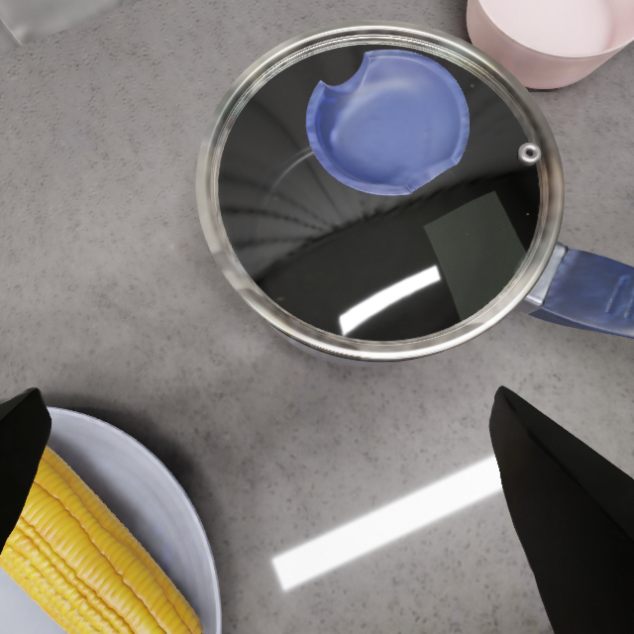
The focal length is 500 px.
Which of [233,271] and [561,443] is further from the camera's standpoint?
[233,271]

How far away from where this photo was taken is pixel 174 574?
274 millimetres

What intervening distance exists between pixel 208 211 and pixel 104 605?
0.189 metres

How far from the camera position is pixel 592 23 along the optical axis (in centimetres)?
34.3

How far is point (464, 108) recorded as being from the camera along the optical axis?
0.616 ft

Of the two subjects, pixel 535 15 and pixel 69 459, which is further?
pixel 535 15

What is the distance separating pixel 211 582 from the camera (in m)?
0.256

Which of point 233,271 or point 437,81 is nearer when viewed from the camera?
point 437,81

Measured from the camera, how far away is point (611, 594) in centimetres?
6.2

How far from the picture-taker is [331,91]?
19.4 cm

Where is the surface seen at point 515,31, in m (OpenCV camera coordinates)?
(0.137, -0.197, 0.343)

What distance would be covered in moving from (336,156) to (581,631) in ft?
0.540

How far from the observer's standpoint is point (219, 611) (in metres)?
0.251

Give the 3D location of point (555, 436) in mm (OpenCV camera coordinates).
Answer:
(37, 19, 77)

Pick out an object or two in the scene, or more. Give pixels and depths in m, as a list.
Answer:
- glass pot lid (392, 149): 0.196 m

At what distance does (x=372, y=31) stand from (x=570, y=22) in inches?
7.30

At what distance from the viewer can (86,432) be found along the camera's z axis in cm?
28.1

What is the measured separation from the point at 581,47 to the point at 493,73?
150 millimetres
